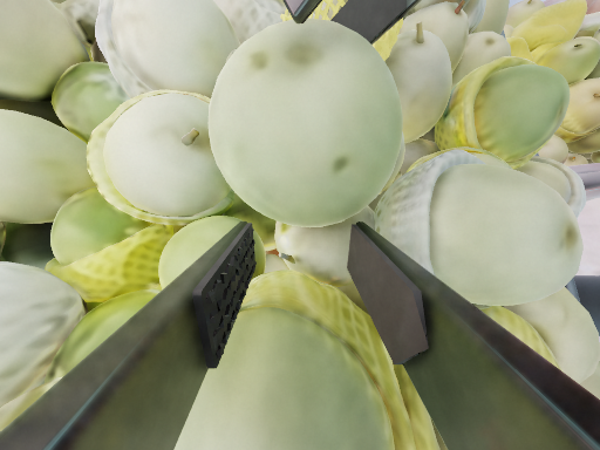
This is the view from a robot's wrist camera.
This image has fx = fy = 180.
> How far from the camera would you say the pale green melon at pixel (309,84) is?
0.058 m
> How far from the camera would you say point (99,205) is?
0.129 m
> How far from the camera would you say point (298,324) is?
0.084 m
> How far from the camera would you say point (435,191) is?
0.098 m
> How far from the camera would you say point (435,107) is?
0.171 m
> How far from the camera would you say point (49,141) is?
0.129 m
